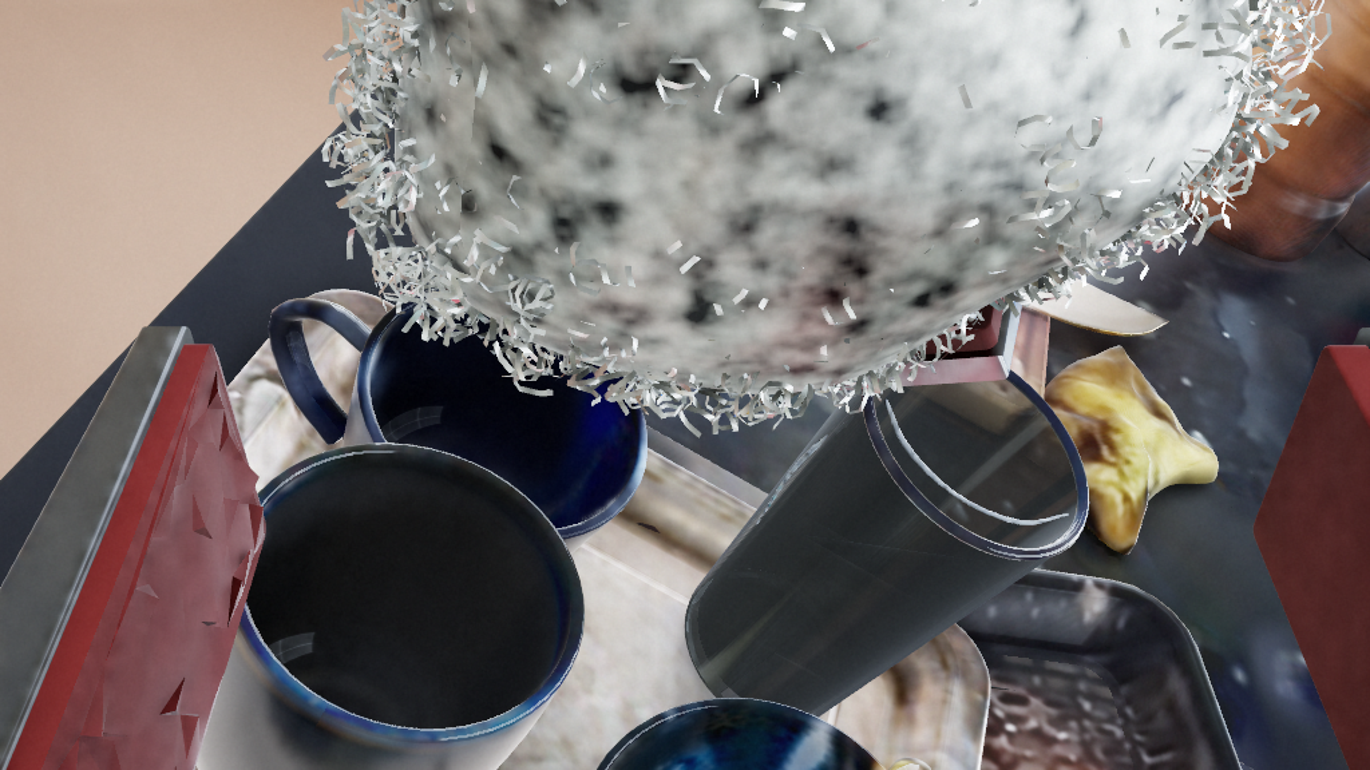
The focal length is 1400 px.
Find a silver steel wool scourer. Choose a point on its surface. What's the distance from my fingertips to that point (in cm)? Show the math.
Where the fingertips would meet: pixel (769, 438), depth ~ 11.4 cm
Silver steel wool scourer: pixel (779, 264), depth ~ 11.4 cm
Forward = object depth - fingertip depth = 11.4 - 11.4 = 0.0 cm
Right of the fingertips ~ 0.1 cm
Down from the fingertips ~ -1.4 cm
Distance = sqrt(forward**2 + right**2 + down**2) = sqrt(0.0**2 + 0.1**2 + (-1.4)**2) = 1.4 cm
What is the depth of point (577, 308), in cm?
12.1
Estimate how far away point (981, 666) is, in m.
0.47
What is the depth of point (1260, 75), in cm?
12.8
